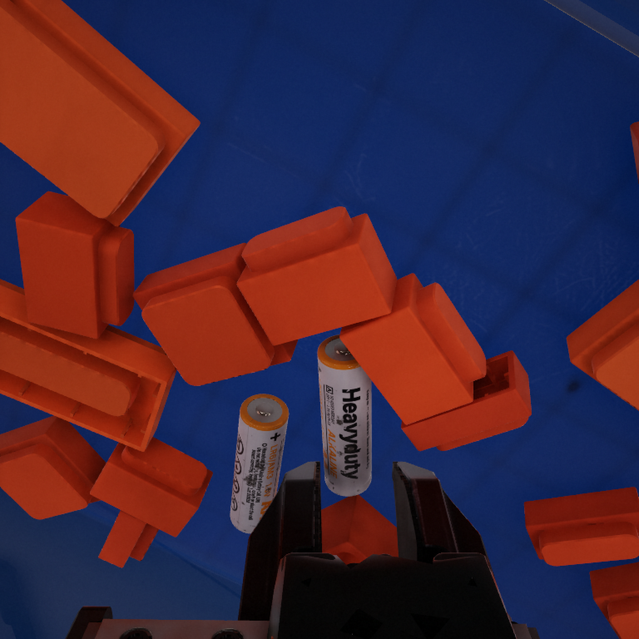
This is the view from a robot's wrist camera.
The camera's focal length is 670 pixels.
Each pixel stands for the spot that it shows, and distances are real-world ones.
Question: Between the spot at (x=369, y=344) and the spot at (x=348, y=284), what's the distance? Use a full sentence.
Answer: The distance separating the spot at (x=369, y=344) and the spot at (x=348, y=284) is roughly 1.7 cm.

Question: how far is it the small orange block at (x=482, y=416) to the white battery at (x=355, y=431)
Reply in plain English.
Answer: Straight-line distance, the small orange block at (x=482, y=416) to the white battery at (x=355, y=431): 3.4 cm.

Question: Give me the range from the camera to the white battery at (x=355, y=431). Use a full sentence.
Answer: The camera's distance to the white battery at (x=355, y=431) comes out to 18.0 cm.

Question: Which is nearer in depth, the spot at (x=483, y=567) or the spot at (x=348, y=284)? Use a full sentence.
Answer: Checking the spot at (x=483, y=567) against the spot at (x=348, y=284), the one with less depth is the spot at (x=483, y=567).

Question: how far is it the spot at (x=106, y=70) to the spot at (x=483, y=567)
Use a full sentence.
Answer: The distance from the spot at (x=106, y=70) to the spot at (x=483, y=567) is 11.9 cm.

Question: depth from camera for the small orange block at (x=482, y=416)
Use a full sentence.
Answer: Seen from the camera, the small orange block at (x=482, y=416) lies at a depth of 16.5 cm.

